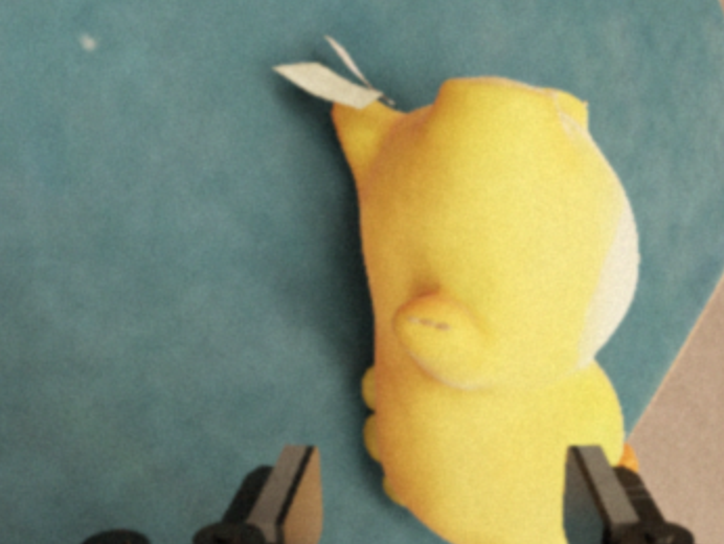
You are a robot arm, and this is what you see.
Let me check the distance from the yellow plush duck at pixel [467, 306] to the surface at [662, 201]. I need it in meters. Answer: 0.272
Estimate how far from the lens the yellow plush duck at pixel [467, 306] is. I need it in meters. Answer: 0.240
Does the surface at [314, 76] sit beyond the 0.68 meters mark from the camera? (yes/no) Answer: no
